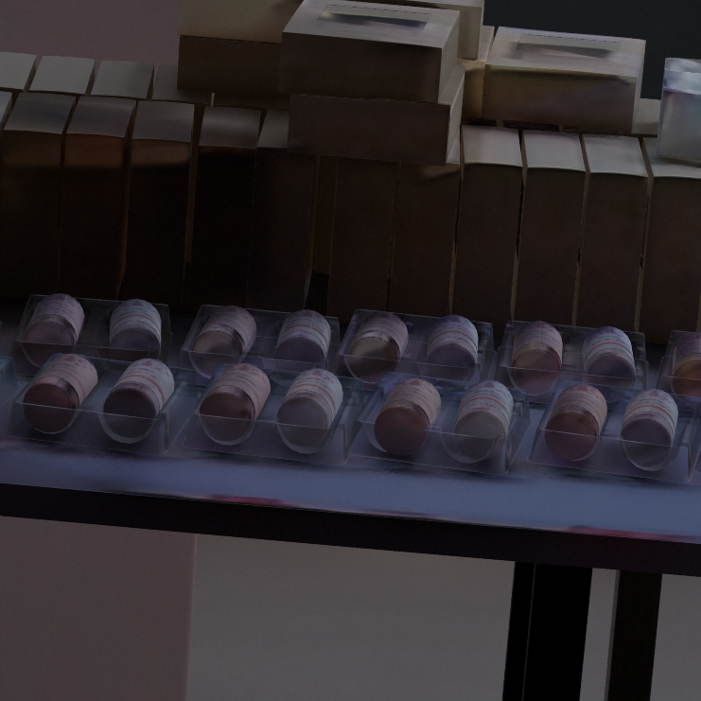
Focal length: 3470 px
Q1. Which of the two, the box at pixel 238,69 or point 118,394, is further from the camera?
A1. box at pixel 238,69

Q2. Give me the depth of point 98,282. (Unit: feet) No need to be exact. Digits only.
A2. 7

Q3. Camera distance of point 219,169, in feet? No need to be exact. Digits only.
A3. 7

Q4. So how far is point 217,1 from the bottle at pixel 134,331, in feet? No need to be exact. Digits only.
A4. 1

Q5. The bottle at pixel 134,331 — depth, in feet? No need to be exact. Digits only.
A5. 6

Q6. What's the distance from my viewpoint to point 0,254, in feet? No need to be exact. Digits only.
A6. 7

Q7. Estimate depth: point 312,217. (Unit: feet) No need to be exact. Digits only.
A7. 7

